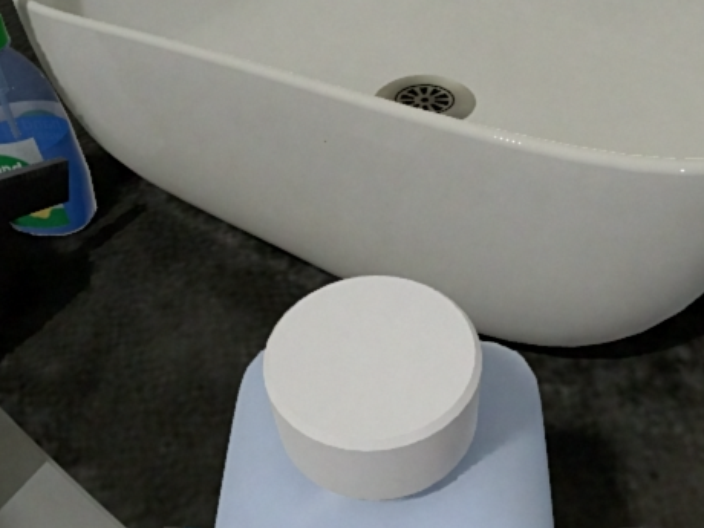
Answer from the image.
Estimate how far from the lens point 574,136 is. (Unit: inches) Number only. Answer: 15.2
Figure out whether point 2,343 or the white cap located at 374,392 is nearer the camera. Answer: white cap located at 374,392
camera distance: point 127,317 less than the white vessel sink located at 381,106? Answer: no
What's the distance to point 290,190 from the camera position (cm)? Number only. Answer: 27.3
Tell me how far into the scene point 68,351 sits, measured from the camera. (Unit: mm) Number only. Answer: 326
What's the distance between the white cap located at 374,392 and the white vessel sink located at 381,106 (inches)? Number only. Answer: 5.2
